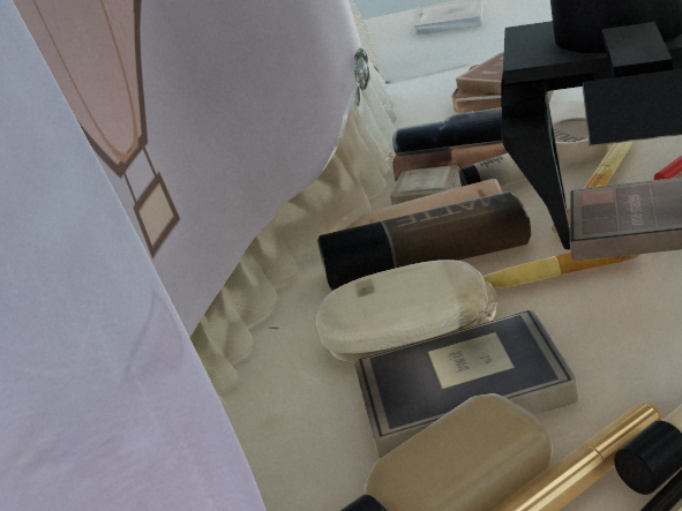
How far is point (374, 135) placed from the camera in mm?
728

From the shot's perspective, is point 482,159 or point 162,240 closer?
point 162,240

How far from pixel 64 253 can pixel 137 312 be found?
33mm

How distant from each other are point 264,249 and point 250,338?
0.227ft

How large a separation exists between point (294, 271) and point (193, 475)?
29.9cm

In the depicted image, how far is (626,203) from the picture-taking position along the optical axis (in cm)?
45.9

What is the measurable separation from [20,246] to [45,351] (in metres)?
0.031

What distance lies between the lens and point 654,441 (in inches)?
14.73

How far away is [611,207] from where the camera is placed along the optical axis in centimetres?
46.0

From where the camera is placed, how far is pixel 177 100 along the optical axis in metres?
0.533

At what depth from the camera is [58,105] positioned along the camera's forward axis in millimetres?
253

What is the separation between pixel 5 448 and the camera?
0.258m

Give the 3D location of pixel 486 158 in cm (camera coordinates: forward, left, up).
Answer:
(67.2, -10.4, 6.9)

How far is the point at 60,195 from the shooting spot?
251mm

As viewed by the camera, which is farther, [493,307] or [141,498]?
[493,307]

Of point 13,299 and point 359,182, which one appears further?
point 359,182

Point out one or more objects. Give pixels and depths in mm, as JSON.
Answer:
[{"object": "white rounded block", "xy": [383, 307], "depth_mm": 489}, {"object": "beige concealer tube", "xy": [637, 461], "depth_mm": 370}, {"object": "brown eyeshadow palette", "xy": [621, 231], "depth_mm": 436}, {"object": "brown foundation bottle", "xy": [488, 224], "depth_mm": 561}]

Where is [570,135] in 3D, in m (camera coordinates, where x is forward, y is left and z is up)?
(0.664, -0.163, 0.085)
